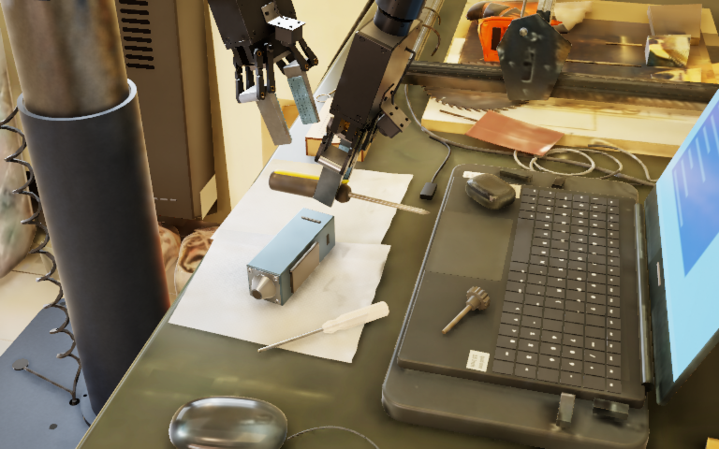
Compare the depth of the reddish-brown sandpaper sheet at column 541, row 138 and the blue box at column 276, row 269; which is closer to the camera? The blue box.
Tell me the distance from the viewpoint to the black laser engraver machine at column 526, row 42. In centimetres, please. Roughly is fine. 122 cm.
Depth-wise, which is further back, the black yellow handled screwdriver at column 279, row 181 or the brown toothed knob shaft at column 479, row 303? The black yellow handled screwdriver.
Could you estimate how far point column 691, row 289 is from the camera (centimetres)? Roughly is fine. 77 cm.
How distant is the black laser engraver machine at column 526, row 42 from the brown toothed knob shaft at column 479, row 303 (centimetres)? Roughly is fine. 53 cm.
